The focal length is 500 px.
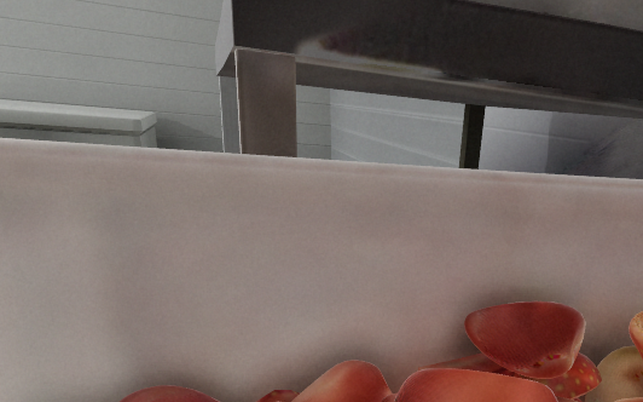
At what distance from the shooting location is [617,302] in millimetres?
135

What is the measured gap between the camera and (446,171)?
12.8 cm

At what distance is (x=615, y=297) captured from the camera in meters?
0.14

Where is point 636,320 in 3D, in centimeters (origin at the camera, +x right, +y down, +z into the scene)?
(8.3, 3.0, 11.3)

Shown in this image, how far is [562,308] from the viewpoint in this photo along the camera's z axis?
0.374 feet

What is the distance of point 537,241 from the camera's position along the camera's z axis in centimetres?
13.1

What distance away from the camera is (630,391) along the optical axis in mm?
113

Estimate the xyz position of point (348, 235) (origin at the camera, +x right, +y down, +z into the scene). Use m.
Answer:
(0.009, 0.010, 0.127)

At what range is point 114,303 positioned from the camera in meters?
0.12

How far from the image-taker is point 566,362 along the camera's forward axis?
10.8 cm

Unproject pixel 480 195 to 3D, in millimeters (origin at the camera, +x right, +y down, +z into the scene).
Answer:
(43, -1, 128)

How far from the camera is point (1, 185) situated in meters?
0.12

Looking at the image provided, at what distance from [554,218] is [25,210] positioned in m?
0.12
